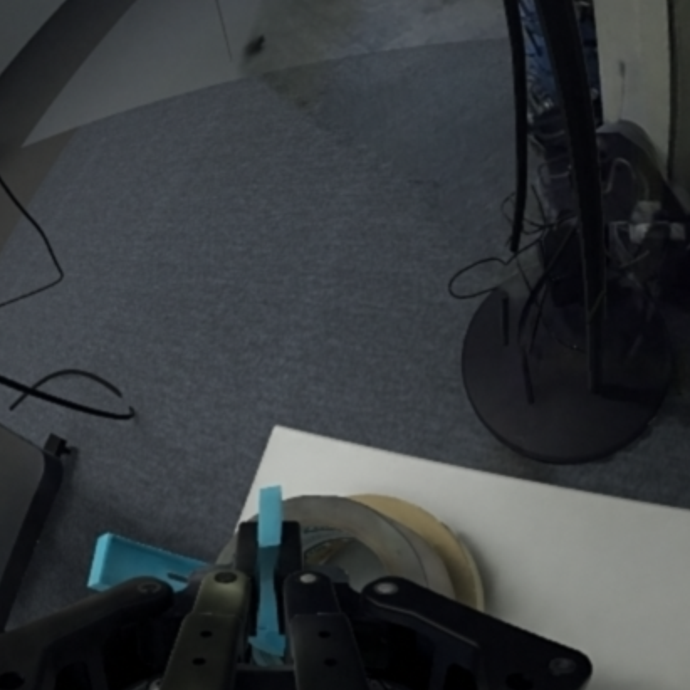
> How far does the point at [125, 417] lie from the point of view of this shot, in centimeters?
The camera is 132.6cm from the point at [125, 417].
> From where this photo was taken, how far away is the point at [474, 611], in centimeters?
It's 10.7cm away.
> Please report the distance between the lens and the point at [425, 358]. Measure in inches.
Depth: 44.9in.
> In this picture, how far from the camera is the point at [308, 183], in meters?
That's 1.547m.
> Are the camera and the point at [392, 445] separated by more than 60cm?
yes
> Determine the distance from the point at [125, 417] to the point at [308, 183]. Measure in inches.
They're about 33.8in apart.
